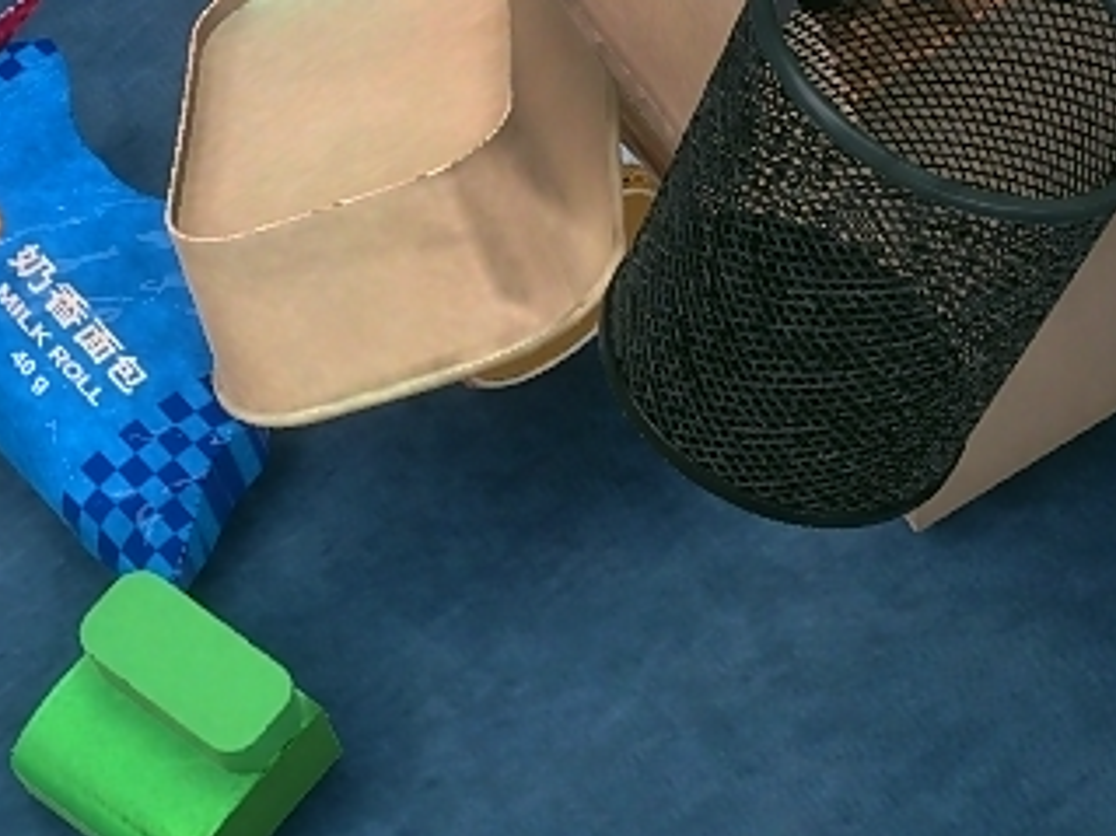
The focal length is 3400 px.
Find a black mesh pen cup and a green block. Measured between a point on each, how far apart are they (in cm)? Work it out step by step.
Black mesh pen cup: pixel (743, 431), depth ≈ 66.9 cm
Green block: pixel (127, 760), depth ≈ 91.9 cm
Offset in the image plane ≈ 19.3 cm
Depth offset = 91.9 − 66.9 = 25.0 cm
Total distance = √(offset in the image plane² + depth offset²) = √(19.3² + 25.0²) = 31.6 cm
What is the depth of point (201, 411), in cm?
96.0
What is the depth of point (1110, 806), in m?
0.950
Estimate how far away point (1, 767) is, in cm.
95.6
